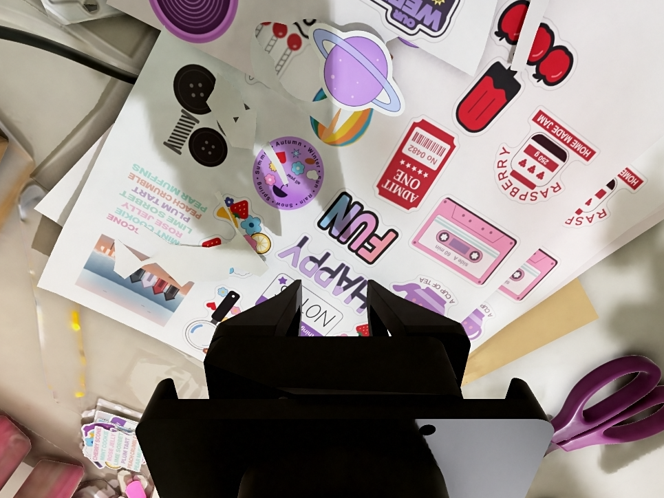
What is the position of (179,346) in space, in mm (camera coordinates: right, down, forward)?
(-98, 63, 238)

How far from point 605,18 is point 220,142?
0.179 meters

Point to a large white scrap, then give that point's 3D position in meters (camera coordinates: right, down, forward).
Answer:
[181,271], at (-0.087, 0.013, 0.214)

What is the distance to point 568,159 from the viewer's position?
0.624 ft

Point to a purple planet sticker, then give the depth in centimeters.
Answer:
(358, 78), 16.9 centimeters

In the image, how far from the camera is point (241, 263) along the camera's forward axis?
0.211 m

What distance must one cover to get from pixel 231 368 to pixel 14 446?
29.0 centimetres

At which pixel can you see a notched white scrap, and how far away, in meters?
[226,95], 0.172 meters

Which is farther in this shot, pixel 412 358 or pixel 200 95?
pixel 200 95

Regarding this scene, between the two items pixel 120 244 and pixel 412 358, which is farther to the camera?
pixel 120 244

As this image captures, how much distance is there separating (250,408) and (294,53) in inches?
5.78

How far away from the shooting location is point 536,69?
17.3 cm

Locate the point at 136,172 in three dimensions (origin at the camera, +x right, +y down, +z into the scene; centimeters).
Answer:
(-9.8, -3.8, 18.6)

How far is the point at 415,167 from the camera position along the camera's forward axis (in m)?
0.190

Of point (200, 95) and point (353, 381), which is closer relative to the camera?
point (353, 381)

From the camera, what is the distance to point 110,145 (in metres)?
0.178

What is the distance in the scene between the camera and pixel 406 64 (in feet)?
0.558

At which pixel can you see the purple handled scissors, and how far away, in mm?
(594, 425), 260 mm

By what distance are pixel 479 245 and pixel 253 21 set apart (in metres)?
0.156

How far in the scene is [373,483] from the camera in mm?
80

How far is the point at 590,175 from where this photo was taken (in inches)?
7.63
